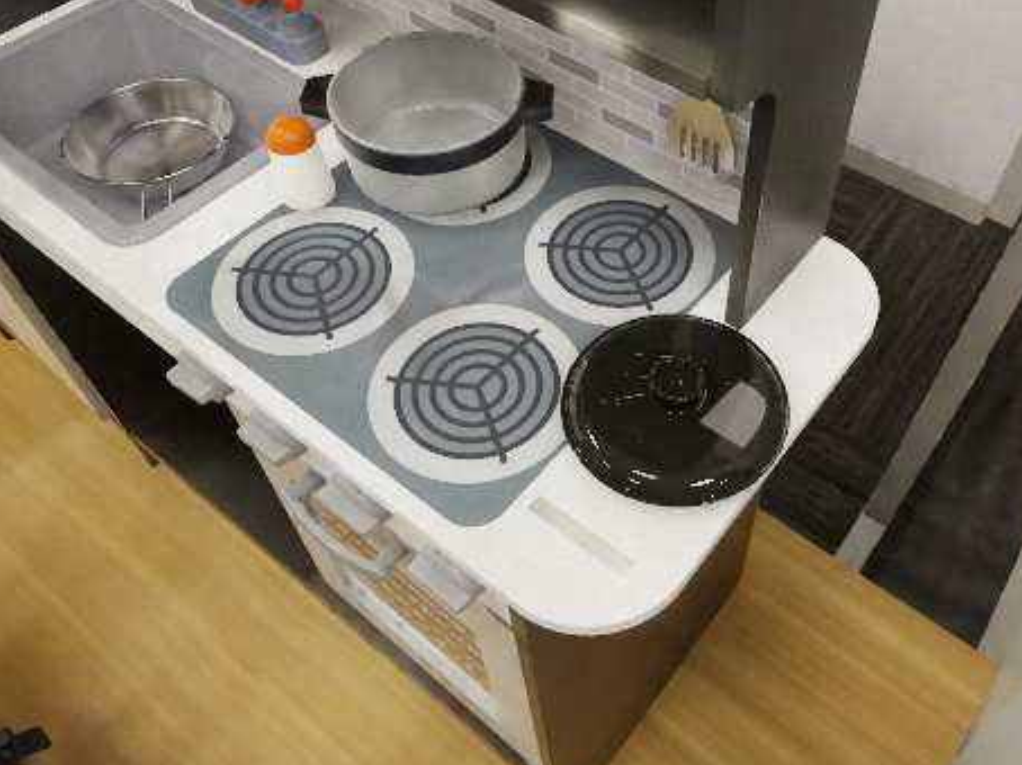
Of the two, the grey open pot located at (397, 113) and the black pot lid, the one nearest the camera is the black pot lid.
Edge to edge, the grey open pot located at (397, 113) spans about 128 millimeters.
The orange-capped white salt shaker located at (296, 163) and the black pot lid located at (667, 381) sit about 269 millimeters from each other.
